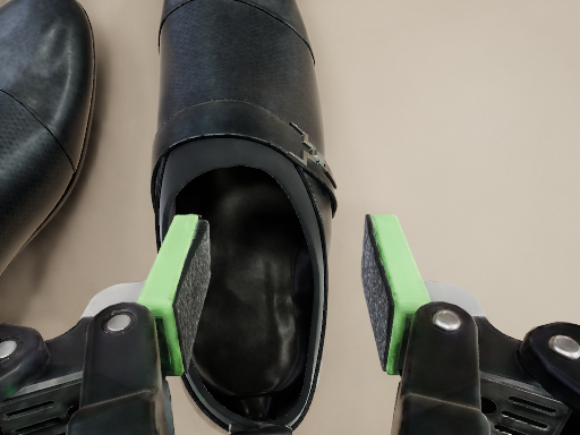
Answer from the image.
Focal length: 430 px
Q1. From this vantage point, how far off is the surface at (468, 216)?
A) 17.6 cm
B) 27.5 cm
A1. B

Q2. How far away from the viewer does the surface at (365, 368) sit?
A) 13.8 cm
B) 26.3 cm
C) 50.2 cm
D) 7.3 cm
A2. B

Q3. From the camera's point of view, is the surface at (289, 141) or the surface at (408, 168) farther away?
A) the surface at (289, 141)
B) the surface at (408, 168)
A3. B

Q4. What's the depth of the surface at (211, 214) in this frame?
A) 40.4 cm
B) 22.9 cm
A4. B

